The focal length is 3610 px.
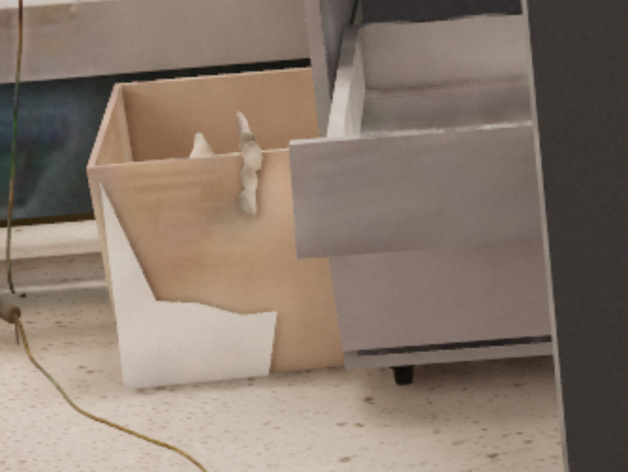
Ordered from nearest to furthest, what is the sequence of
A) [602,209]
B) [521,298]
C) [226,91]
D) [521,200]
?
[602,209] < [521,200] < [521,298] < [226,91]

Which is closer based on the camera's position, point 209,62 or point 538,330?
point 538,330

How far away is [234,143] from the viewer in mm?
5254

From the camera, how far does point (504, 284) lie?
4.693 m

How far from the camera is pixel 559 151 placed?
3.972 meters

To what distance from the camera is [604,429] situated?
4078 millimetres

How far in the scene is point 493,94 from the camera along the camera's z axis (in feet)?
15.524

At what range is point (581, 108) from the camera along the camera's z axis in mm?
3956

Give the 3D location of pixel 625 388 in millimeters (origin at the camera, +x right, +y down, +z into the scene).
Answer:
(351, 172, 4062)

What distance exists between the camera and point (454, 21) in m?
4.773

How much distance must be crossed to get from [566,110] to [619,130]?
0.208ft

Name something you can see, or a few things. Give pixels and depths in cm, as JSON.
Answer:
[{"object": "white flat sheet", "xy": [151, 346], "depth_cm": 494.0}]

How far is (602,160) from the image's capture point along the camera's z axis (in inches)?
156.53

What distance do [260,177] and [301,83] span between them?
38.7 cm

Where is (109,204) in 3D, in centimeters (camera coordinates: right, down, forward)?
(-27.5, -4.3, 487.5)

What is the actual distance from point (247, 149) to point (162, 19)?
0.478m

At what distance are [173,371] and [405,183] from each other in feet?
2.536

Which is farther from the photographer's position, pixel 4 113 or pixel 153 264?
pixel 4 113
